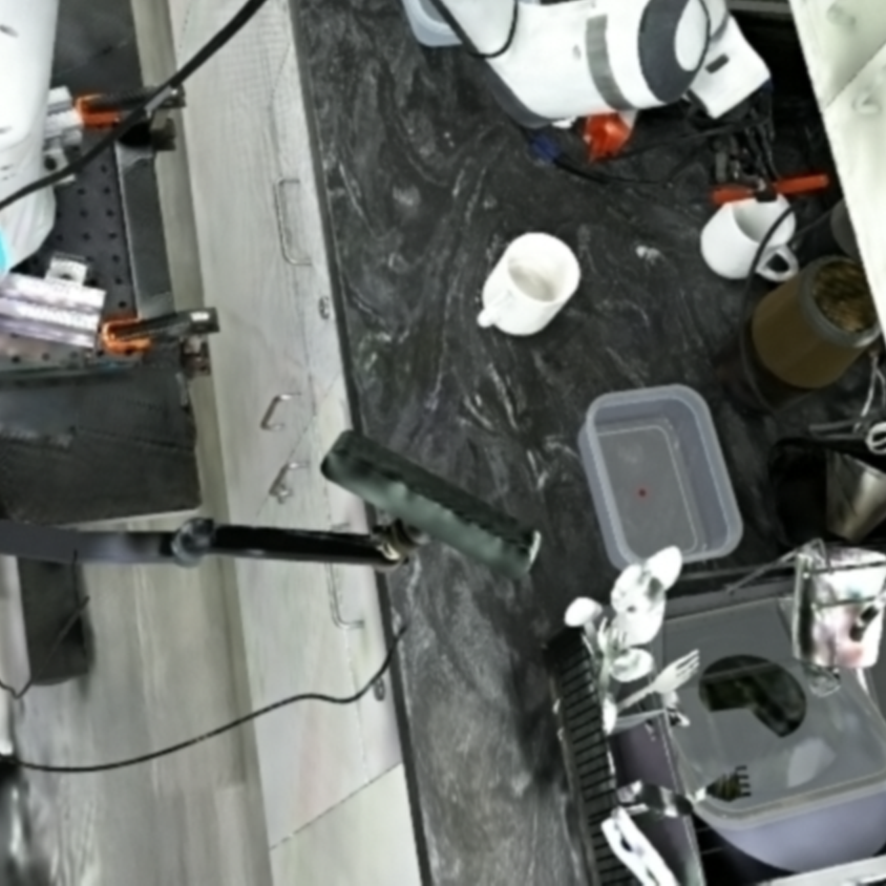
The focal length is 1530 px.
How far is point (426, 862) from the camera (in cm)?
134.5
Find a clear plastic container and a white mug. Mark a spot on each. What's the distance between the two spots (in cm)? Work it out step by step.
Clear plastic container: at (665, 432), depth ≈ 160.4 cm
White mug: at (526, 298), depth ≈ 150.1 cm
Offset across the image ≈ 19.3 cm
Depth offset = 160.4 - 150.1 = 10.3 cm
Distance = √(offset across the image² + depth offset²) = √(19.3² + 10.3²) = 21.9 cm
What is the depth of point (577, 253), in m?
1.652
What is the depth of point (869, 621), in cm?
121.7
